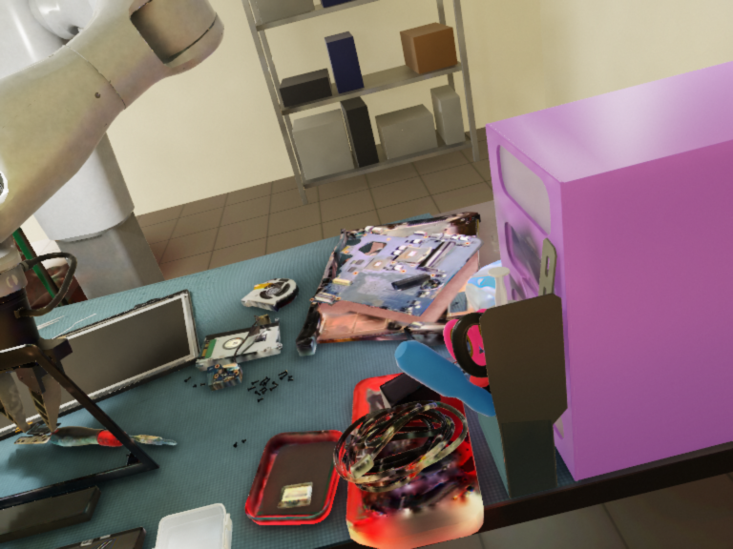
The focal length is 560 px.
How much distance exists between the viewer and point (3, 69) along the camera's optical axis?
33.27 inches

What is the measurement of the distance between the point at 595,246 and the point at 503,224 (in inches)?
5.36

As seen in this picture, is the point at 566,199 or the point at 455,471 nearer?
the point at 566,199

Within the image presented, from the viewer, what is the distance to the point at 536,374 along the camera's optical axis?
41.5 centimetres

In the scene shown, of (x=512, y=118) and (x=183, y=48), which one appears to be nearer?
(x=512, y=118)

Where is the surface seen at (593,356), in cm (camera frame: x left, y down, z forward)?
(-16.8, 6.1, 41.5)

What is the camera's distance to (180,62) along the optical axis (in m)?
0.632

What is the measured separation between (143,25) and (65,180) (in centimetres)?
18.8

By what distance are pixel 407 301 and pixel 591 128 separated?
368mm

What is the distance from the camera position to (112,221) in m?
0.997

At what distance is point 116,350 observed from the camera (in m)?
0.817

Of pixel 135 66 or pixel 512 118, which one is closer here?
pixel 512 118

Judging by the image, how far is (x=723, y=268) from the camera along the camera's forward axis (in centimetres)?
39.0

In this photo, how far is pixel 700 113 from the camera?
0.391 metres

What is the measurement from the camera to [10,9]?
2.640ft

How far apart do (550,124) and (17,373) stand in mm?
572

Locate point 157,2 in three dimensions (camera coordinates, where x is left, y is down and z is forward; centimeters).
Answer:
(22.2, -29.0, 59.5)
